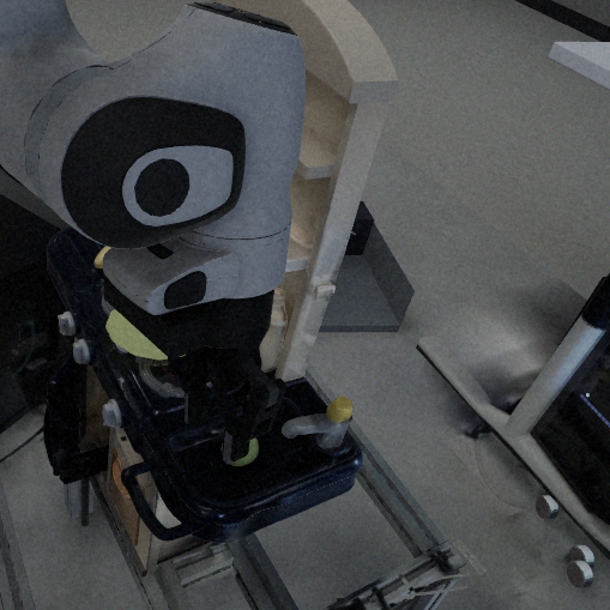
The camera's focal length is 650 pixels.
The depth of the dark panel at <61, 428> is 29.5 inches.
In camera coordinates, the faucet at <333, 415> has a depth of 23.8 inches.
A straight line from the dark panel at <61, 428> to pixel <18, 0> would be 19.9 inches long.
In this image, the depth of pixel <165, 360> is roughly 26.4 inches.
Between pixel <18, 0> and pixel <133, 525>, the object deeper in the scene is pixel <133, 525>.
